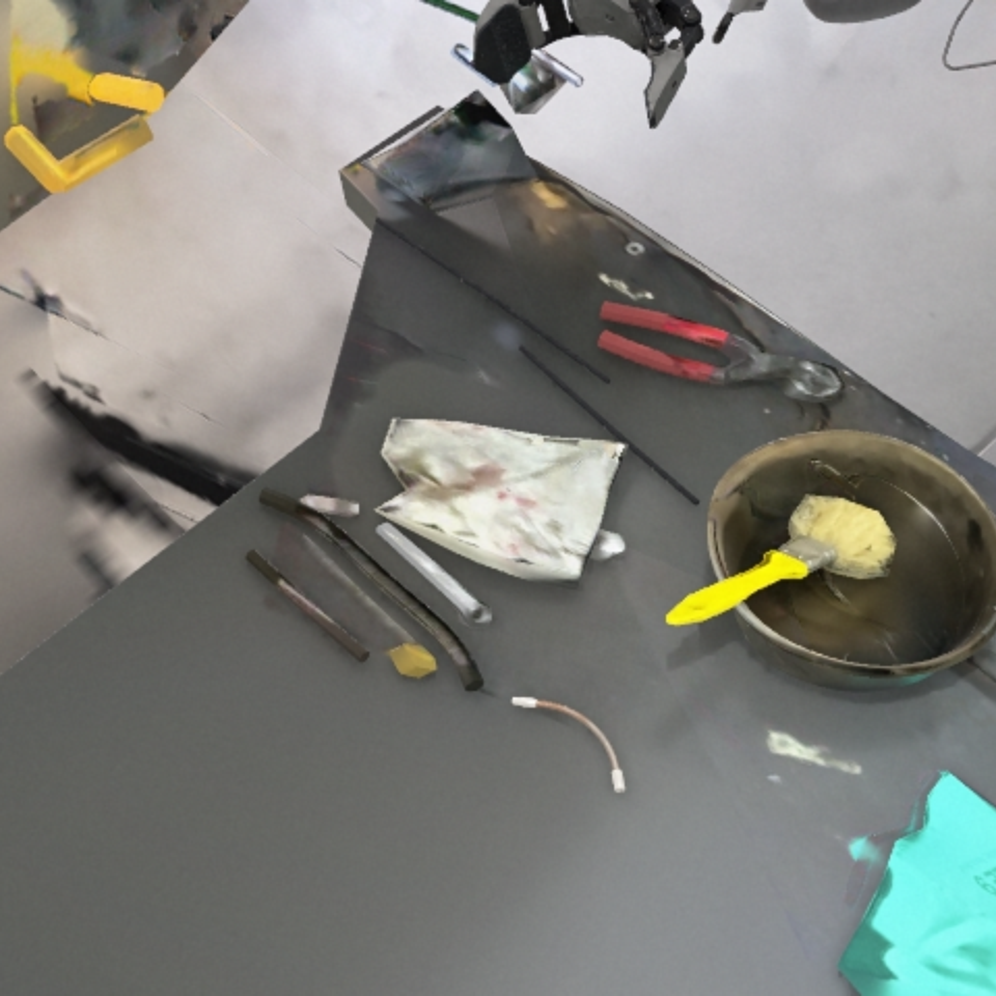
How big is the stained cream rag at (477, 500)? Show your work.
Real span: about 14.1 cm
Edges: (407, 491), (602, 516)
Span in pixels = sqrt((602 - 407)^2 + (516 - 491)^2) = 197 px
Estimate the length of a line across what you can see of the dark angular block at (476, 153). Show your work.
Real span: about 10.8 cm
Edges: (409, 196), (514, 130)
Span in pixels = sqrt((514 - 409)^2 + (196 - 130)^2) = 124 px
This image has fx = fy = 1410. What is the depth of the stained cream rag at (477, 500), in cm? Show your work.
Depth = focal length * real span / span in pixels = 1410 * 14.1 / 197 = 100.9 cm
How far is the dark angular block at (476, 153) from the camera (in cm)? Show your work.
Depth = focal length * real span / span in pixels = 1410 * 10.8 / 124 = 122.8 cm
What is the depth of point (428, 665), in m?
0.951
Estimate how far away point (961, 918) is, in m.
0.800
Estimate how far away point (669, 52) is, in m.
0.872
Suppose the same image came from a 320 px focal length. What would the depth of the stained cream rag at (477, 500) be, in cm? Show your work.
Depth = focal length * real span / span in pixels = 320 * 14.1 / 197 = 22.9 cm
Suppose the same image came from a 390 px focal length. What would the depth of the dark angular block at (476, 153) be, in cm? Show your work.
Depth = focal length * real span / span in pixels = 390 * 10.8 / 124 = 34.0 cm
